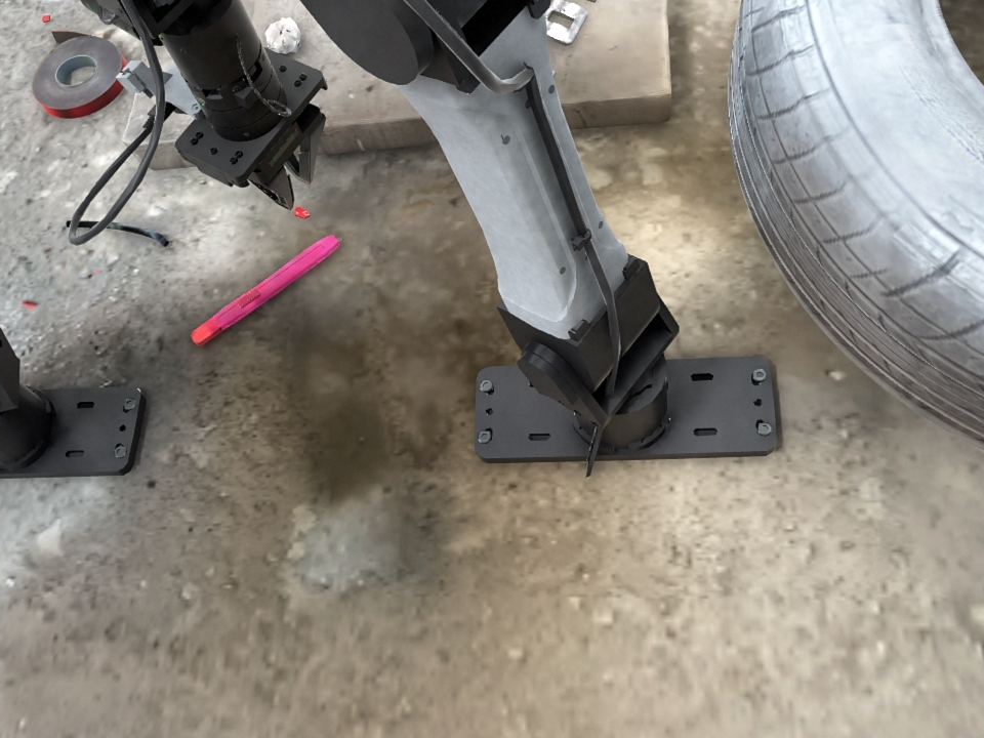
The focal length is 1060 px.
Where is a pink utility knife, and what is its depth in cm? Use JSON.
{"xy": [274, 281], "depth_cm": 83.3}
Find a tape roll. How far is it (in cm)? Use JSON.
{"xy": [62, 103], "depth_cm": 96.2}
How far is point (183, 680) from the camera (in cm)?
70.7
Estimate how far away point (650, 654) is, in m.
0.652
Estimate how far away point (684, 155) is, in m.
0.812
